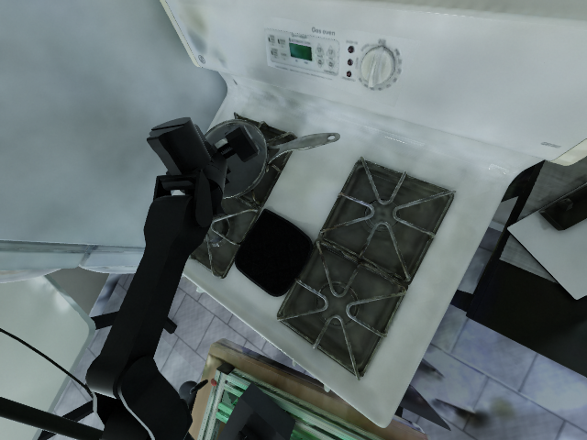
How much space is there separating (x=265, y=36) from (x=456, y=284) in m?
0.58

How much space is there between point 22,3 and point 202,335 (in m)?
1.72

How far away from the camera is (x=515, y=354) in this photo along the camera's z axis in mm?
1043

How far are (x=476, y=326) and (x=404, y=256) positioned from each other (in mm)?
1081

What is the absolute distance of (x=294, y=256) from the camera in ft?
1.66

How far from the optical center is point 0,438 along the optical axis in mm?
891

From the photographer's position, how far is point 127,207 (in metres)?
0.58

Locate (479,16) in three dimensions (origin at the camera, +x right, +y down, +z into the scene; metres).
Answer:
(0.199, -0.218, 0.223)

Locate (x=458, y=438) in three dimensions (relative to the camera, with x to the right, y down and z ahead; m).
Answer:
(0.833, 1.106, 1.048)

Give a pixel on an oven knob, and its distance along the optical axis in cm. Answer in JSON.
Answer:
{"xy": [374, 65], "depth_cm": 29.5}

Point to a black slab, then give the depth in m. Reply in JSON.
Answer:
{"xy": [275, 272], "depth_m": 0.515}

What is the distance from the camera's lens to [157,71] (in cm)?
49.9

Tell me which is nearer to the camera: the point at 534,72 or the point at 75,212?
the point at 534,72

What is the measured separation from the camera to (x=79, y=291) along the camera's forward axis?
160.4cm

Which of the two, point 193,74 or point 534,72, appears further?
point 193,74

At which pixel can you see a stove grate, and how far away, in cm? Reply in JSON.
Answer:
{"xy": [370, 206], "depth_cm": 45.1}

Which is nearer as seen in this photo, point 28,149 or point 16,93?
point 16,93

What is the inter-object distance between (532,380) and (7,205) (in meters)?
1.99

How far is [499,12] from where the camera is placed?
0.21 m

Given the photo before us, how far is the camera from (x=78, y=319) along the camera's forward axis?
884 millimetres

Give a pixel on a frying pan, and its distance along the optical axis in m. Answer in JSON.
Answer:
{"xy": [293, 147], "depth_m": 0.447}
